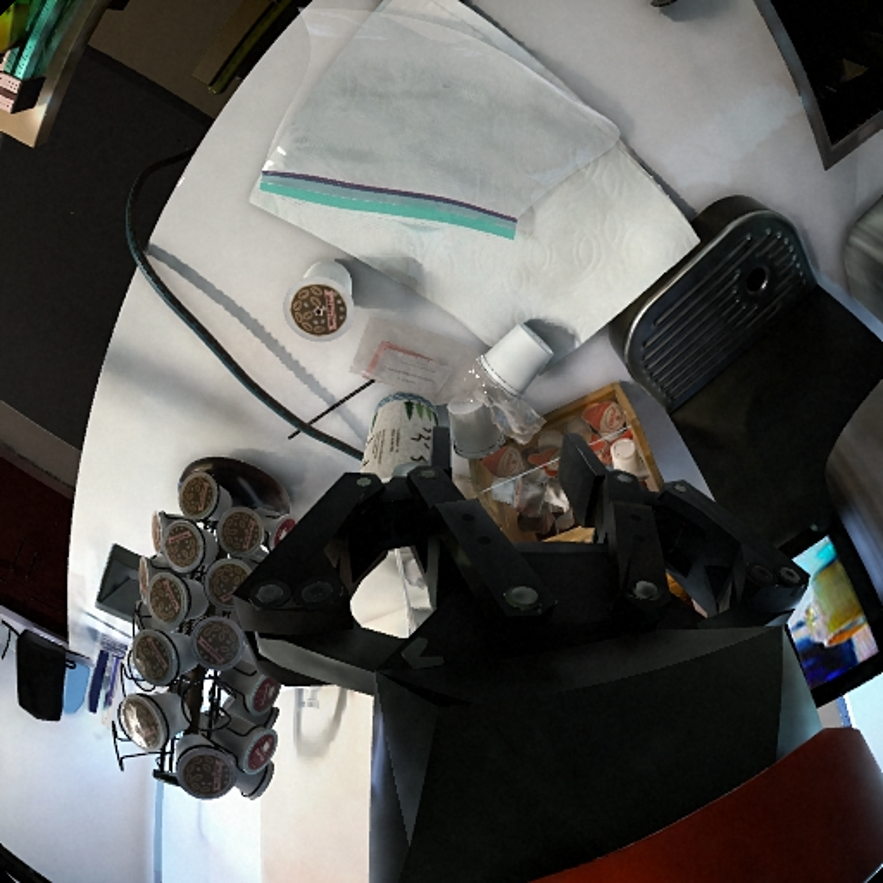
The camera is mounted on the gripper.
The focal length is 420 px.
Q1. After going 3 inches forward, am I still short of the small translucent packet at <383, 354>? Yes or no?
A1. Yes

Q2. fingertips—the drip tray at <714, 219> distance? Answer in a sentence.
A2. I'd put it at 10.0 inches.

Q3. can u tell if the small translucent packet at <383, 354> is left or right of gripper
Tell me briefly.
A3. Confirmed: left.

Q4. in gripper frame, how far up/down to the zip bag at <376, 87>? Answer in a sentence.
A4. It's 7.6 inches up in the gripper's frame.

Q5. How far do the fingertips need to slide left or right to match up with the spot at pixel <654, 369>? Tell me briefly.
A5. 6.1 inches to the right, more or less.

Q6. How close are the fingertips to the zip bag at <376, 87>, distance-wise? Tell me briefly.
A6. Close to 9.0 inches.

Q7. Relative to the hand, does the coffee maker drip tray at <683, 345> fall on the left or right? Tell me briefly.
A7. Looks like right.

